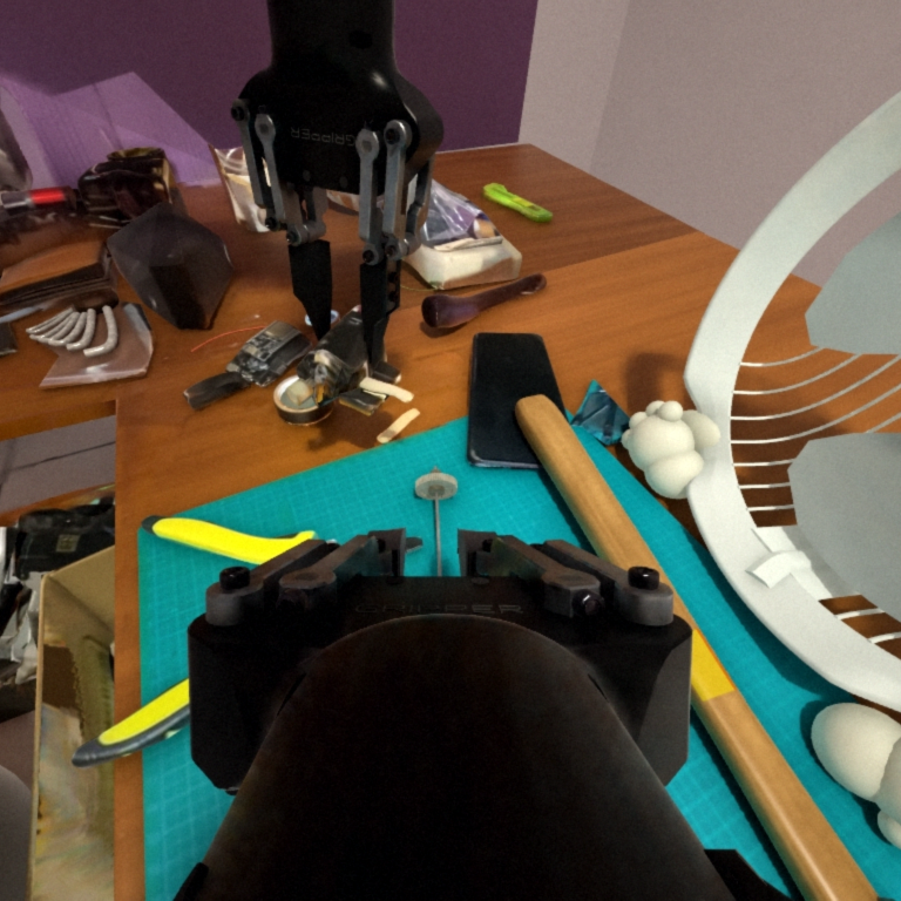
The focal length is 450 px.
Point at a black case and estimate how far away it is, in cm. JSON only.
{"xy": [176, 248], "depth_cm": 40.0}
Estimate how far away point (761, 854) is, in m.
0.173
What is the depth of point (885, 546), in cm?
20.6
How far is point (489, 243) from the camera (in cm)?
48.5
